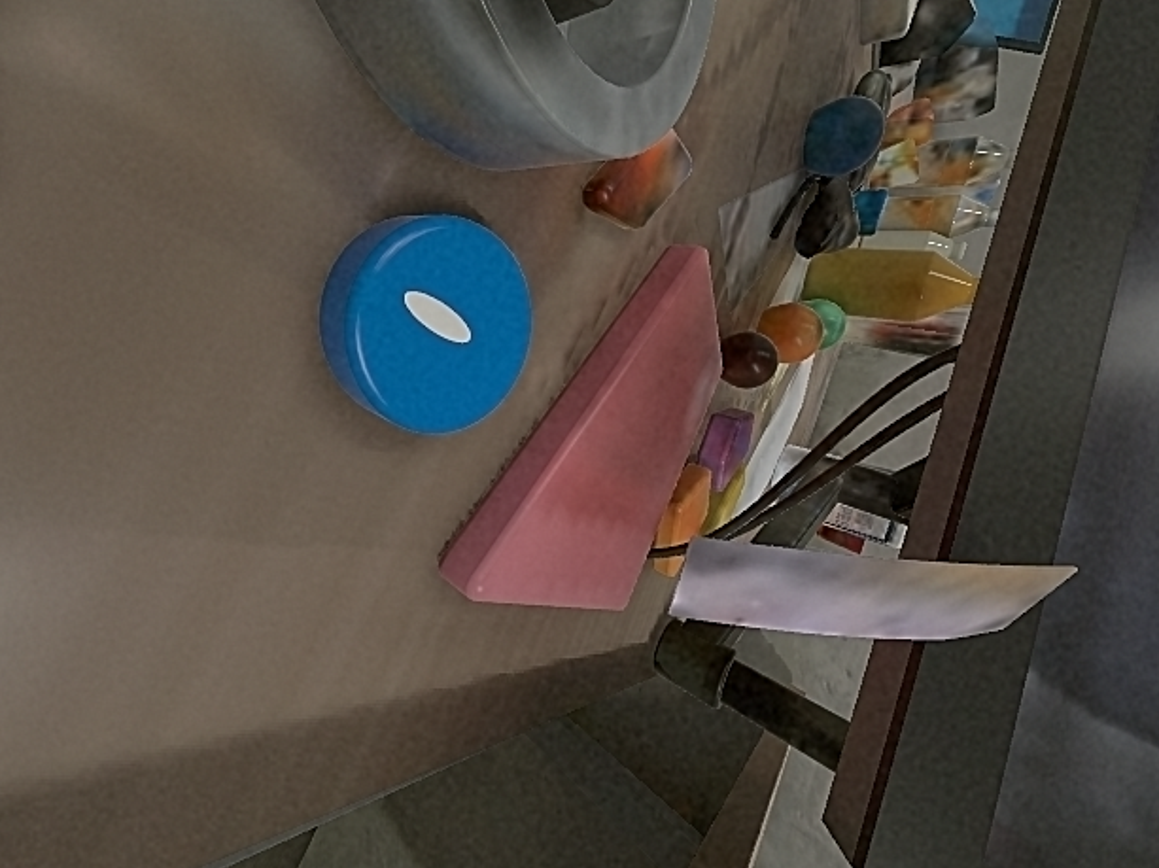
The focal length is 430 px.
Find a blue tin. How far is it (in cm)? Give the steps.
Position in the image: (432, 341)
Endpoints: (425, 216), (425, 432)
Size in the image = 432 - 216 = 216 px
Actual size ≈ 5.7 cm
Distance = focal length * actual size / size in the image = 430 * 5.7 / 216 = 11.3 cm
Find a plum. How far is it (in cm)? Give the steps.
Position in the image: (747, 360)
Endpoints: (749, 330), (749, 389)
Size in the image = 389 - 330 = 59 px
Actual size ≈ 4.5 cm
Distance = focal length * actual size / size in the image = 430 * 4.5 / 59 = 32.8 cm
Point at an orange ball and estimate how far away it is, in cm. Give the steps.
Position in the image: (800, 322)
Endpoints: (775, 306), (811, 355)
Size in the image = sqrt((811 - 775)^2 + (355 - 306)^2) = 61 px
Actual size ≈ 5.6 cm
Distance = focal length * actual size / size in the image = 430 * 5.6 / 61 = 39.5 cm
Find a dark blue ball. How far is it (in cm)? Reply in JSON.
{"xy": [827, 146], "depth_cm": 37.2}
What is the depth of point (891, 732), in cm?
10.2
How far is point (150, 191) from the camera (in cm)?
8.4
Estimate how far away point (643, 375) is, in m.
0.206
